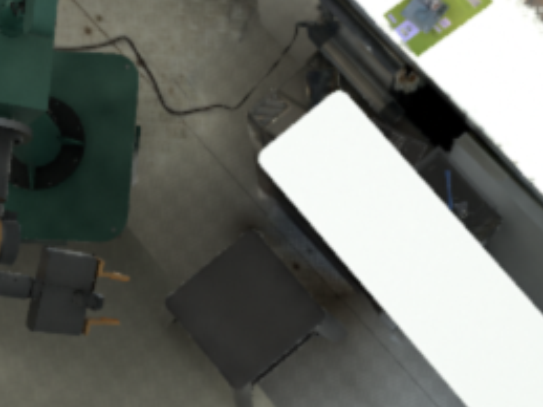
Which has more distance from the camera: pixel [361, 70] or pixel [63, 322]? Answer in JSON.
Answer:
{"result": "pixel [361, 70]"}
Let me know the depth of pixel [497, 196]. Give it in metres. Answer in JSON.
Answer:
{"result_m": 2.59}
What's the camera depth reading for pixel [539, 204], in metres? Answer in JSON.
Answer:
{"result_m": 2.52}
